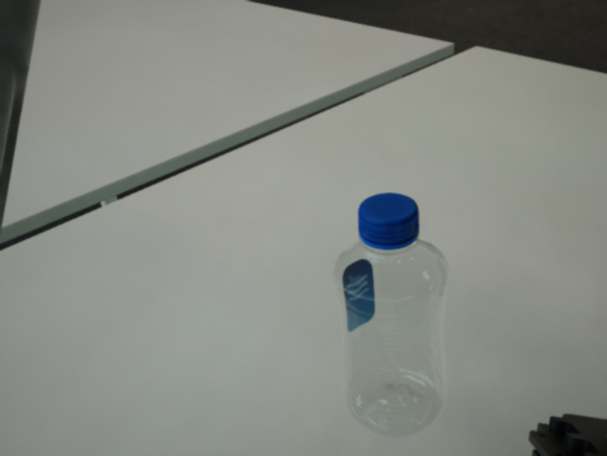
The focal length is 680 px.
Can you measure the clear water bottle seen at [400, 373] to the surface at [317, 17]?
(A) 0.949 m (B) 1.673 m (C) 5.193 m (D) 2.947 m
(A)
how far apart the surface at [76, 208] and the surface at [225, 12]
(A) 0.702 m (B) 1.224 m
(A)
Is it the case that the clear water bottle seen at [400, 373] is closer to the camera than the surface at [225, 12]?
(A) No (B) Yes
(B)
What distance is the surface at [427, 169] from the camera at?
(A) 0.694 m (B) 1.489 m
(A)
